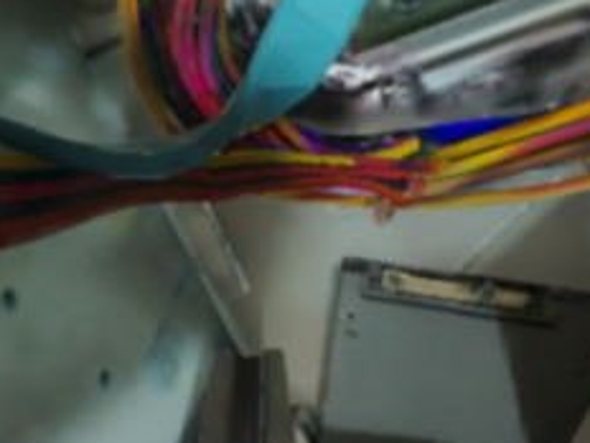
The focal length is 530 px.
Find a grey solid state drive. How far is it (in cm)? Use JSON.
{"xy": [487, 395], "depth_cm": 14.8}
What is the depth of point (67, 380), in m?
0.104
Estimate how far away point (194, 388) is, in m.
0.144
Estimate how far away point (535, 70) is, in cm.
10.8
